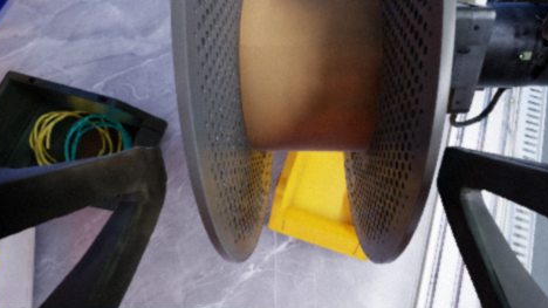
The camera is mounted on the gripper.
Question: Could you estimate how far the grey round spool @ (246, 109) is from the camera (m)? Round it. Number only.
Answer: 0.13

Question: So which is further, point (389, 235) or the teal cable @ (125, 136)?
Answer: teal cable @ (125, 136)

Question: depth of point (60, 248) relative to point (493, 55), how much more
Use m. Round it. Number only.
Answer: 0.24

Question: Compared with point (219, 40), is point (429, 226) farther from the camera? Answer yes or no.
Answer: yes

